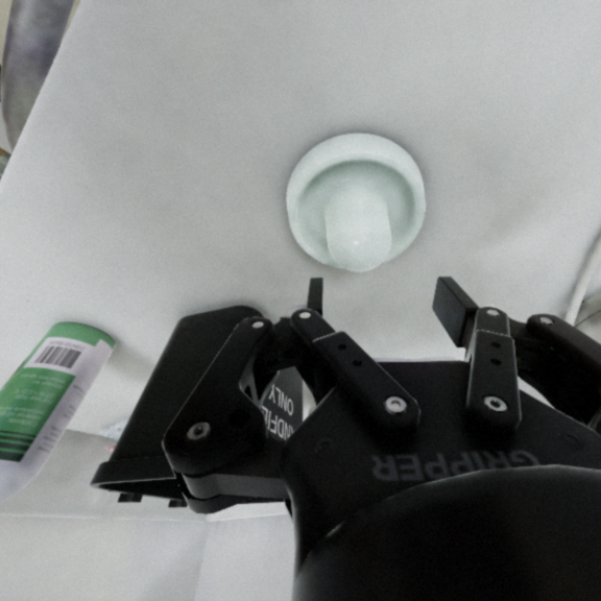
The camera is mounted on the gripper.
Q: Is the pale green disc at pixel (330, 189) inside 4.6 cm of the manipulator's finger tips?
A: No.
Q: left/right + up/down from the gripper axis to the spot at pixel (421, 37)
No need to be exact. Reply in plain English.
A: 2 cm to the right and 12 cm up, roughly.
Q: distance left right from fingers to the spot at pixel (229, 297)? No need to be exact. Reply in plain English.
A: Maybe 13 cm to the left.
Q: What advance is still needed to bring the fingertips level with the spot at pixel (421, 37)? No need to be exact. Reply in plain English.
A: Close to 5 cm.
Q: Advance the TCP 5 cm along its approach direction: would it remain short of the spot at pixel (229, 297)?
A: Yes.
